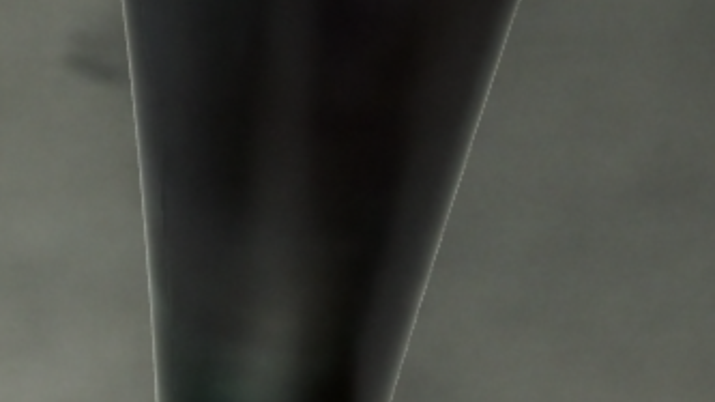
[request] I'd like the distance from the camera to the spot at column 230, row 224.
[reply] 2.6 inches
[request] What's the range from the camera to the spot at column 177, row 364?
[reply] 3.0 inches
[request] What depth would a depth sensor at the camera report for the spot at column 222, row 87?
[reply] 2.4 inches
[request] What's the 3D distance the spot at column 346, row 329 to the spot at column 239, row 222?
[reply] 0.4 inches
